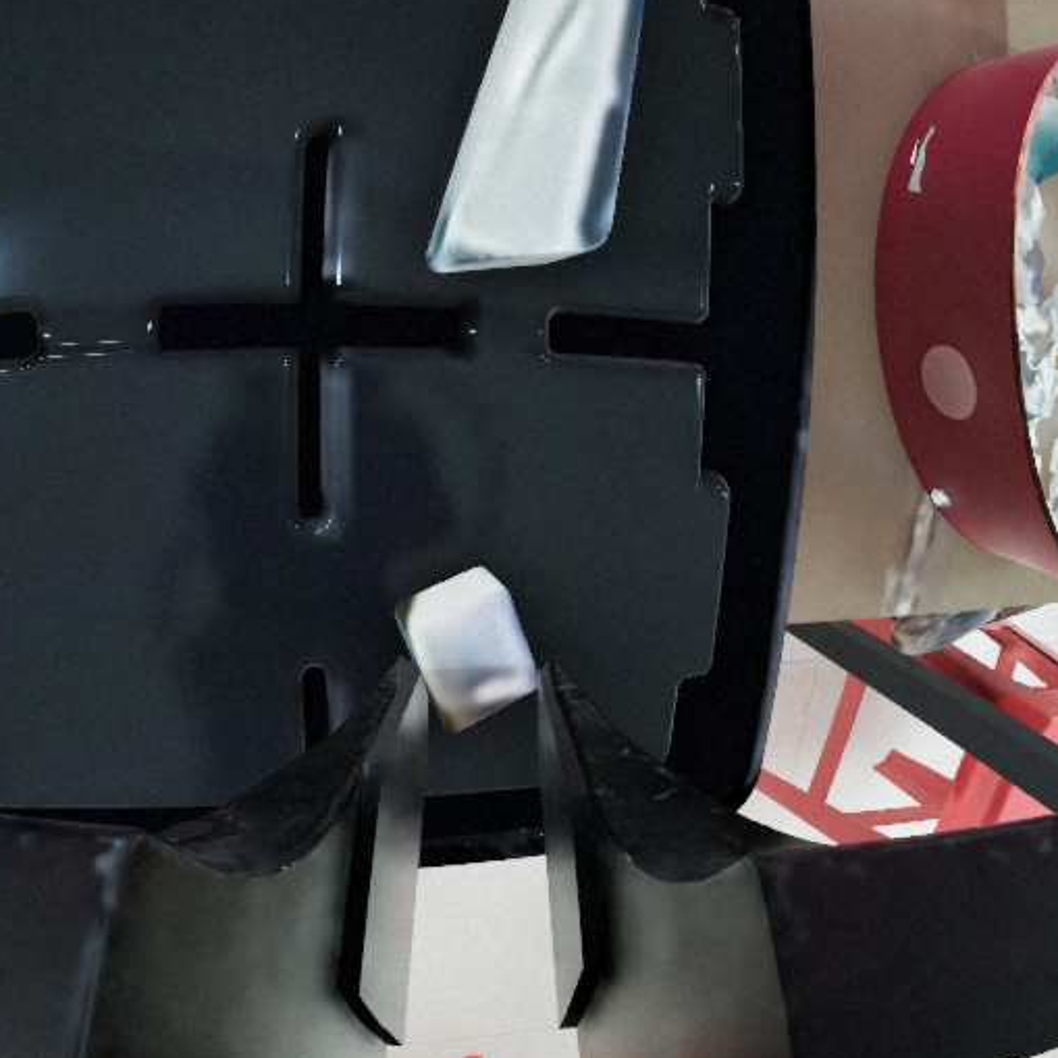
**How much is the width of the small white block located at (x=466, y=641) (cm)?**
Close to 1.9 cm.

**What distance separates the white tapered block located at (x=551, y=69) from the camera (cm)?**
It's about 11.3 cm away.

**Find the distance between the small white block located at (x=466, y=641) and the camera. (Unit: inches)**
About 5.4 in from the camera.

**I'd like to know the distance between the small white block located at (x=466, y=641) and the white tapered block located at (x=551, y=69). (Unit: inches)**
It comes to 3.8 in.

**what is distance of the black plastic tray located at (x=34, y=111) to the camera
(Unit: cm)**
That's 11.5 cm.

